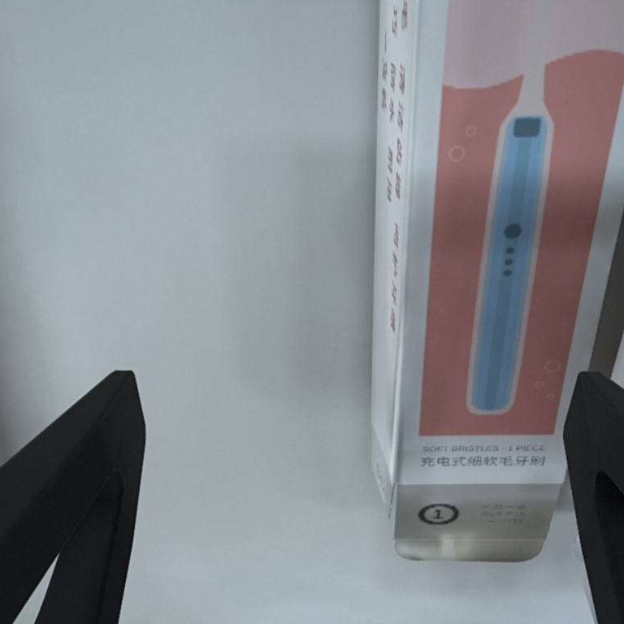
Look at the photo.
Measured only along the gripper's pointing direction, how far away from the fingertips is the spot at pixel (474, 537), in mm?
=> 56mm
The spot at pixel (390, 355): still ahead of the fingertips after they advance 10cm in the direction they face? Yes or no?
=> No
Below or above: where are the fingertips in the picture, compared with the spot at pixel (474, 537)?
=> Above
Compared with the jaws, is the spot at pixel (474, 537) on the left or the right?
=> Right
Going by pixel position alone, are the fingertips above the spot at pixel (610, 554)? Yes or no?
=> Yes
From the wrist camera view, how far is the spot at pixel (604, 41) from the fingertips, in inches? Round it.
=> 3in
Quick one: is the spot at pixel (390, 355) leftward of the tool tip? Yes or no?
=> No
